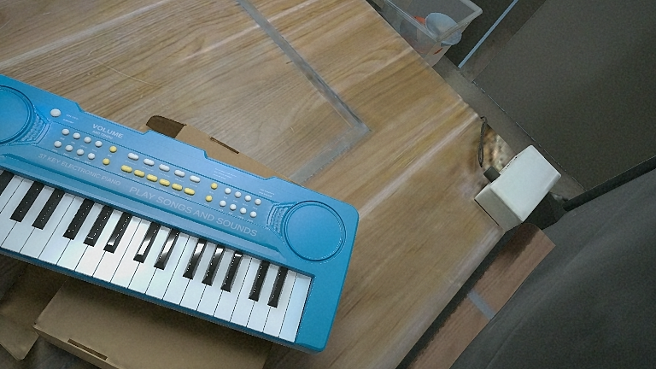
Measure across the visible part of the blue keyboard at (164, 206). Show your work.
Actual span ≈ 16.3 cm
Edge pixels: (135, 297), (185, 142)
Apparent span = √((185 − 135)² + (297 − 142)²) = 163 px
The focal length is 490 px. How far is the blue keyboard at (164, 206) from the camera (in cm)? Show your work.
Depth = focal length × actual span ÷ apparent span = 490 × 16.3 ÷ 163 = 49.0 cm
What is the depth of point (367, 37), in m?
0.88
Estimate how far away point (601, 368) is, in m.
0.43
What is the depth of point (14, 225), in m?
0.45
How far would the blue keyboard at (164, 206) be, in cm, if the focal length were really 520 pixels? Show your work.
Depth = focal length × actual span ÷ apparent span = 520 × 16.3 ÷ 163 = 52.0 cm
